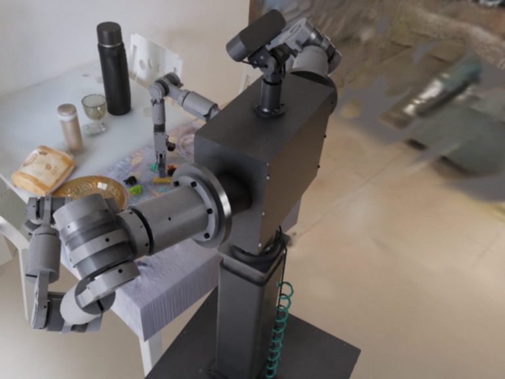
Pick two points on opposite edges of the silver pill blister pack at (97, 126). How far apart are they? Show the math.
True span ≈ 8.9 cm
Edge pixels: (84, 130), (105, 125)
Span in the image = √((105 - 84)² + (130 - 125)²) = 22 px
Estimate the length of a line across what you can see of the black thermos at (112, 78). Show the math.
True span ≈ 11.2 cm
Edge pixels: (102, 80), (128, 76)
Span in the image = √((128 - 102)² + (80 - 76)²) = 26 px
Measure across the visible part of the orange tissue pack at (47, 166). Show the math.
True span ≈ 20.5 cm
Edge pixels: (25, 189), (62, 152)
Span in the image = √((62 - 25)² + (189 - 152)²) = 52 px
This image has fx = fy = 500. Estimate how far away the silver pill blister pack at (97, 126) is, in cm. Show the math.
Distance from the camera = focal length · true span / span in the image = 500 · 8.9 / 22 = 202.3 cm
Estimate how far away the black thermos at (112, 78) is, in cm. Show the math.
Distance from the camera = focal length · true span / span in the image = 500 · 11.2 / 26 = 215.4 cm
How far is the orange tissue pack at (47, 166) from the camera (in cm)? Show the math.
Distance from the camera = focal length · true span / span in the image = 500 · 20.5 / 52 = 197.1 cm
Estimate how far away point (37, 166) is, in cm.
185.3
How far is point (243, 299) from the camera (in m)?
1.361
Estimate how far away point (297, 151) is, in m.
1.035
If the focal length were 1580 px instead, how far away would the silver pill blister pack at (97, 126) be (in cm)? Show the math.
Distance from the camera = focal length · true span / span in the image = 1580 · 8.9 / 22 = 639.2 cm
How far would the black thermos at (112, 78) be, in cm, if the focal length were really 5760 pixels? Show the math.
Distance from the camera = focal length · true span / span in the image = 5760 · 11.2 / 26 = 2481.2 cm
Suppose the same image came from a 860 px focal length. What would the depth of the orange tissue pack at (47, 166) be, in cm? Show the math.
Distance from the camera = focal length · true span / span in the image = 860 · 20.5 / 52 = 339.0 cm
